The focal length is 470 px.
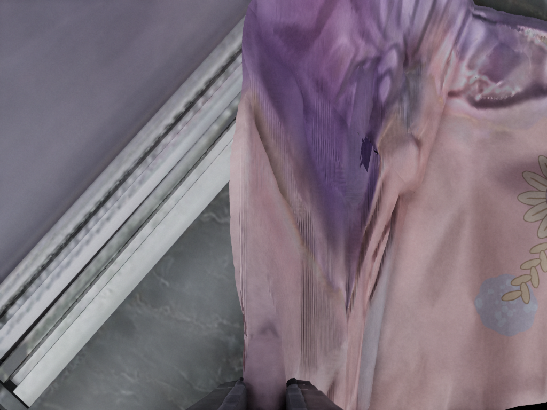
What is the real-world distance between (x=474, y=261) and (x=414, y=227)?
45 millimetres

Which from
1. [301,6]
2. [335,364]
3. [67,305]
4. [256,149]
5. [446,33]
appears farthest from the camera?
[67,305]

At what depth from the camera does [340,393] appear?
19.0cm

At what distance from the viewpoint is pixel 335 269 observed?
0.19 metres

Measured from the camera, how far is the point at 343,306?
0.20 m

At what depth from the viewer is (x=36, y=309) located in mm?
359

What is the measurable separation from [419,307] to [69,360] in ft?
0.80

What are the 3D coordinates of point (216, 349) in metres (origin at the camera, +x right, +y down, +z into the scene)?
(-0.038, 0.097, 0.316)

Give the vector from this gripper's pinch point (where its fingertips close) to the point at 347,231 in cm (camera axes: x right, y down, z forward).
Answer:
(3.5, -2.7, 10.9)

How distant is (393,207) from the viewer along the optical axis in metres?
0.29

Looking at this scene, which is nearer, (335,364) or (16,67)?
(335,364)

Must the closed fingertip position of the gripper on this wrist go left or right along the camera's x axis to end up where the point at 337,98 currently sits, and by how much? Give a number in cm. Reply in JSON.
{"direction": "right", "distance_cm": 3.0}

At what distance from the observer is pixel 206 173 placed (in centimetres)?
34.2

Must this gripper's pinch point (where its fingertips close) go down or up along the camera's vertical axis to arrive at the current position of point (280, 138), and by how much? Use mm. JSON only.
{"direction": "up", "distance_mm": 60}

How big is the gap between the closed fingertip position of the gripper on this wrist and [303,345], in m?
0.05

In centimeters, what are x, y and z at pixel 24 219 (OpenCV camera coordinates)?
(-17.6, 1.0, 33.5)

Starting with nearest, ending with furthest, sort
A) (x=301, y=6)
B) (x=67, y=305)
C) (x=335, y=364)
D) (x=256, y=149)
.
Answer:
(x=256, y=149), (x=301, y=6), (x=335, y=364), (x=67, y=305)

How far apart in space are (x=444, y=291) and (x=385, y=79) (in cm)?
14.6

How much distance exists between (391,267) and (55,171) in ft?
0.77

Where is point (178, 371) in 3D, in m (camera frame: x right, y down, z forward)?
(-0.063, 0.111, 0.315)

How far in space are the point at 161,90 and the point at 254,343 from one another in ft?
0.96

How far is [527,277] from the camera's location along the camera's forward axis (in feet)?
1.00

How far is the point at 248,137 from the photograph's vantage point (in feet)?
0.43

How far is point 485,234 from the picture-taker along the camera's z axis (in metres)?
0.31

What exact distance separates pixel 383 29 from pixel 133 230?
0.708 feet

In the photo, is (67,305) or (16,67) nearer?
(16,67)

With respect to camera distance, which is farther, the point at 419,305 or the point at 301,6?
the point at 419,305
